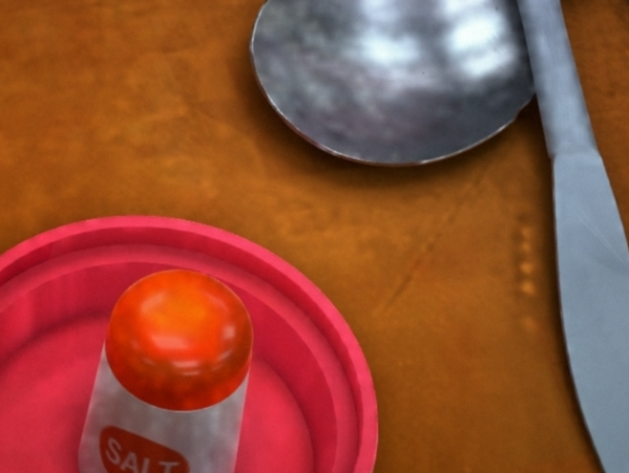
Operator: Distance of the spot at pixel (237, 87) from the lens? (in millimetres)
Robot: 608 mm.
Operator: I'd like the distance from the camera to the spot at pixel (373, 377). (in millimetres)
Robot: 564 mm.
Operator: what is distance of the spot at pixel (94, 365) to the camera
(in millimetres)
Robot: 548 mm.
Operator: Tell me the distance from the camera to the spot at pixel (495, 119). (in millimetres)
Robot: 606 mm.
Operator: Is the spot at pixel (614, 193) more distant from the camera than 1000 mm?
Robot: No.
Operator: I need to know which is nearer the camera, the spot at pixel (51, 15) or the spot at pixel (236, 447).
Robot: The spot at pixel (236, 447).
